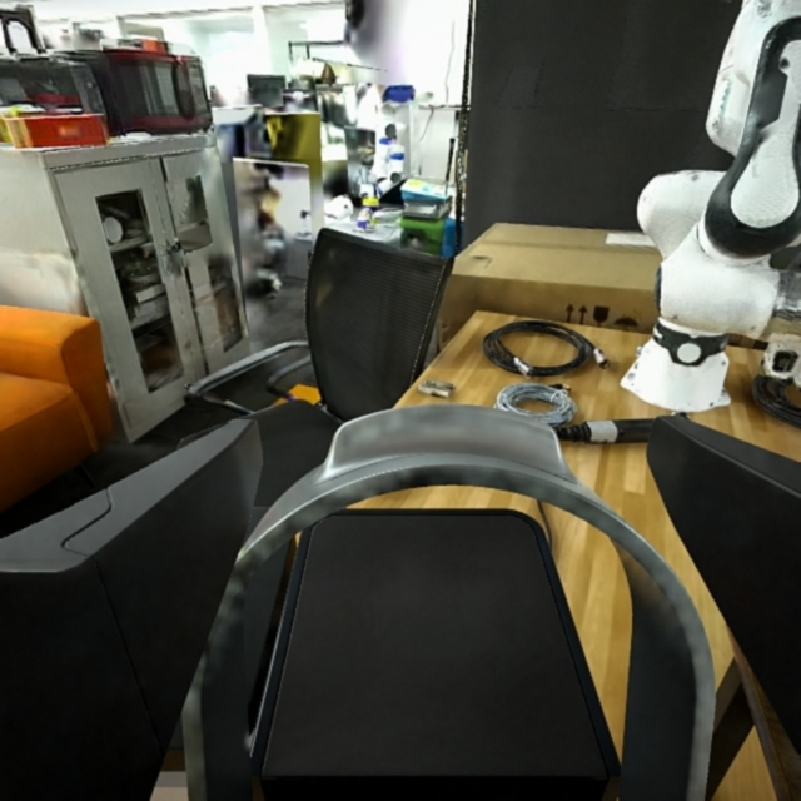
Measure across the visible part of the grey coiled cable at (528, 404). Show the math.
True span ≈ 13.9 cm
Endpoints: (496, 403), (575, 406)
Span in pixels = √((575 - 496)² + (406 - 403)²) = 79 px
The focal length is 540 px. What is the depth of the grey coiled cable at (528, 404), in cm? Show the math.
Distance from the camera = focal length × true span / span in pixels = 540 × 13.9 / 79 = 95.0 cm
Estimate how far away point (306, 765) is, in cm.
17.1
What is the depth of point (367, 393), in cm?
131.4
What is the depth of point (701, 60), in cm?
153.1
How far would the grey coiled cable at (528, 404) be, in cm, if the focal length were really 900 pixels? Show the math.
Distance from the camera = focal length × true span / span in pixels = 900 × 13.9 / 79 = 158.4 cm
